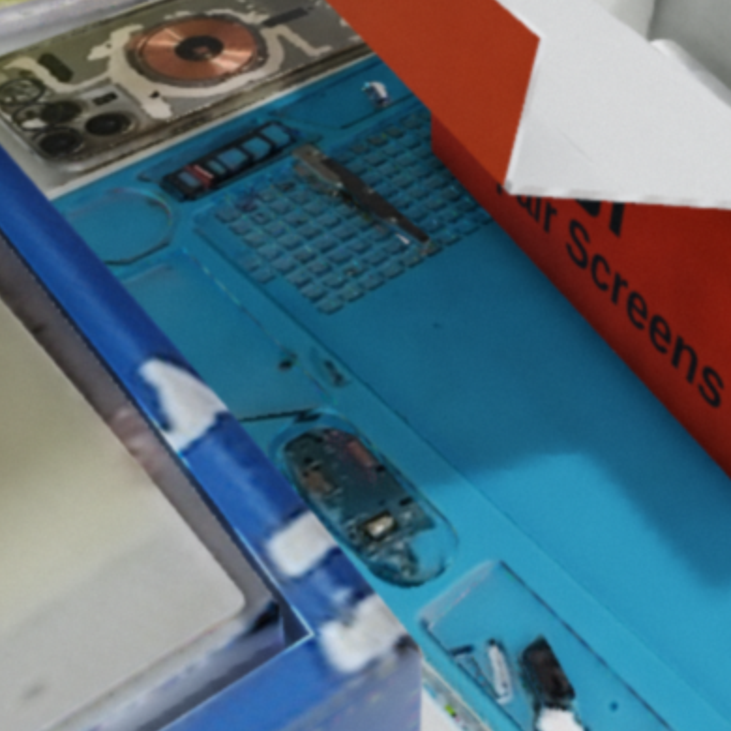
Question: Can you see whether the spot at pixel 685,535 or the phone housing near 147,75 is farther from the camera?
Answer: phone housing near 147,75

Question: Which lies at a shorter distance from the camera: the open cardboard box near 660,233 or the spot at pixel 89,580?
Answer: spot at pixel 89,580

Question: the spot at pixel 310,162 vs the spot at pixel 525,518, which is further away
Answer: spot at pixel 310,162

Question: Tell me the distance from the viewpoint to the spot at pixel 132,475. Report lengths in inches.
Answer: 4.2

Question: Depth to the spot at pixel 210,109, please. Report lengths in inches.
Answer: 15.4

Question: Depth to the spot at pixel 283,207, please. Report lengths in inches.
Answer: 14.2

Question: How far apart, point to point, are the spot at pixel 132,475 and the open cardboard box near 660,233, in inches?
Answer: 7.4

